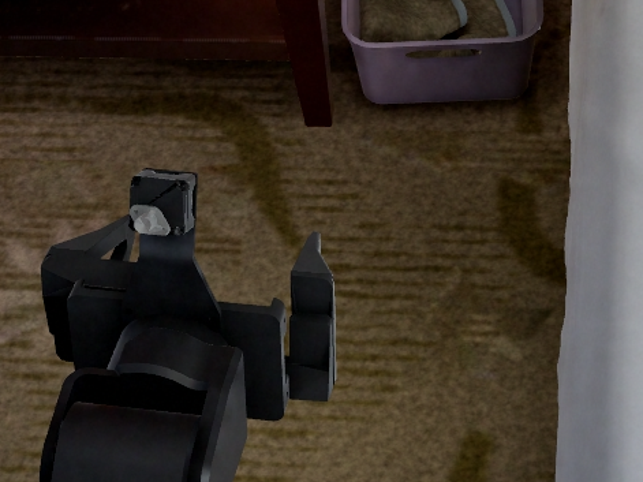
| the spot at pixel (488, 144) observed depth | 1.77 m |
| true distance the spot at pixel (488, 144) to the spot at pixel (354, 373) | 0.25 m |
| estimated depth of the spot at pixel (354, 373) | 1.65 m |
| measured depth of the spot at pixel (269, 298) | 1.70 m |
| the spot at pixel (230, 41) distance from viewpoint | 1.72 m |
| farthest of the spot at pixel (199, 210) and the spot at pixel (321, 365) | the spot at pixel (199, 210) |
